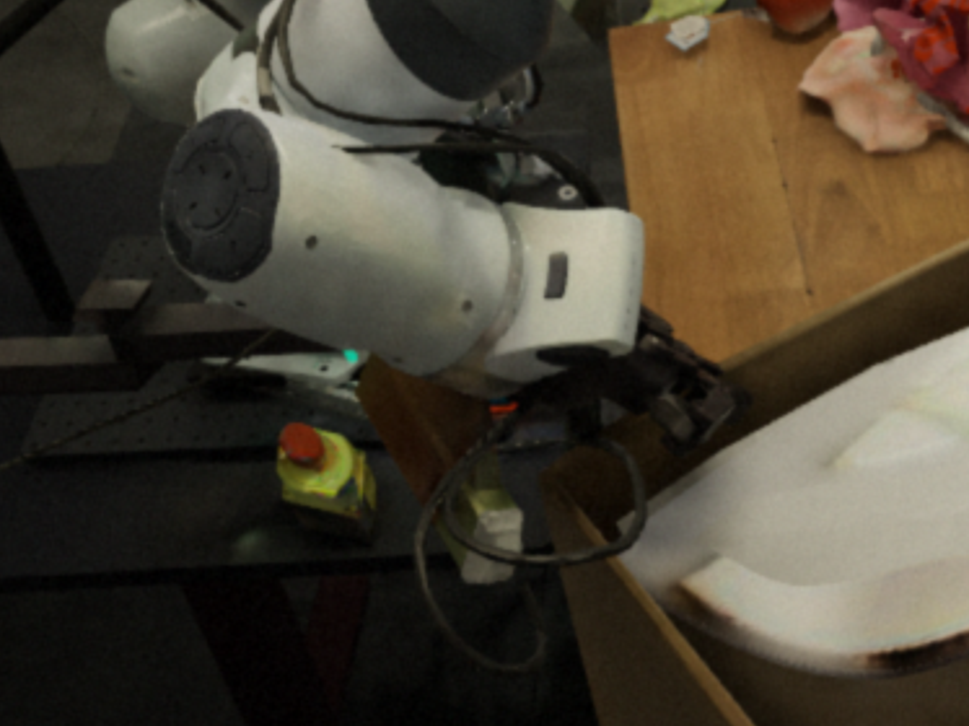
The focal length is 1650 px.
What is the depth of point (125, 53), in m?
1.265
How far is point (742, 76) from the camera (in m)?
1.645
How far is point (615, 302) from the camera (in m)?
0.721
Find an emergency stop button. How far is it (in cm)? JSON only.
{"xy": [317, 499], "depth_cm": 136.2}
